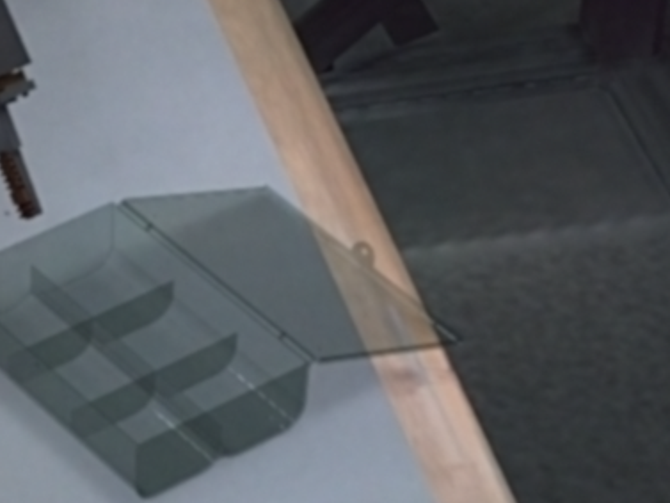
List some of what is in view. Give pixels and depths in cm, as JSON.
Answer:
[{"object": "clear divided box", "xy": [214, 331], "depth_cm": 221.6}]

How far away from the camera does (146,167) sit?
2.357m

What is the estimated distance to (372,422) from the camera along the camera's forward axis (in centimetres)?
218.4

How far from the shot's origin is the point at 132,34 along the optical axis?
8.093 feet

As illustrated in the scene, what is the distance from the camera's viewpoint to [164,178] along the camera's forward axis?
2.350 m

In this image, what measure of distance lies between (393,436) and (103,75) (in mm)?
377

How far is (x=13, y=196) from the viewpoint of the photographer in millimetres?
2189

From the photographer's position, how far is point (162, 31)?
8.110ft

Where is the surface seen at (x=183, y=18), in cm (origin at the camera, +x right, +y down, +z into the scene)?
(-9.7, -14.9, 248.4)

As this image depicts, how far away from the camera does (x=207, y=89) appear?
242.5cm

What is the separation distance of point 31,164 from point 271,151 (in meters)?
0.147

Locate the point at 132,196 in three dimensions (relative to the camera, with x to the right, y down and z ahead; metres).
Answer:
(-0.122, -0.033, 2.334)

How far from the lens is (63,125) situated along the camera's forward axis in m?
2.386
